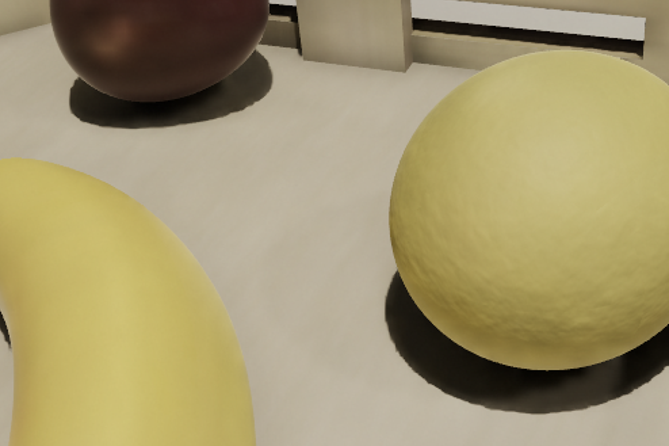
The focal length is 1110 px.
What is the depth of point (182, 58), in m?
0.263
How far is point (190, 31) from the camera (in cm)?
25.9
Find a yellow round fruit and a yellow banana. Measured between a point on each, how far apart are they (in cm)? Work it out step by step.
Yellow round fruit: pixel (518, 151), depth ≈ 16.9 cm
Yellow banana: pixel (165, 377), depth ≈ 15.5 cm
Difference in the image plane ≈ 6.2 cm
Depth difference = 16.9 - 15.5 = 1.4 cm
Distance = √(difference in the image plane² + depth difference²) = √(6.2² + 1.4²) = 6.4 cm
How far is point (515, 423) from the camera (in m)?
0.186
